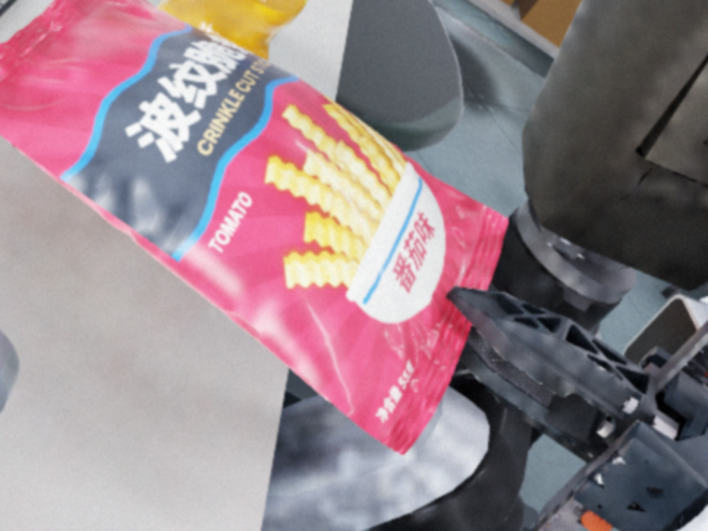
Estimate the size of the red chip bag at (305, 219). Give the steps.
Actual size ≈ 19.6 cm
Endpoints: (45, 10), (463, 346)
Apparent size = √((463 − 45)² + (346 − 10)²) = 536 px
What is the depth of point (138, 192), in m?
0.302
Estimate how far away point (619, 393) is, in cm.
33.3
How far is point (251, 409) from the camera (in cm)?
44.0
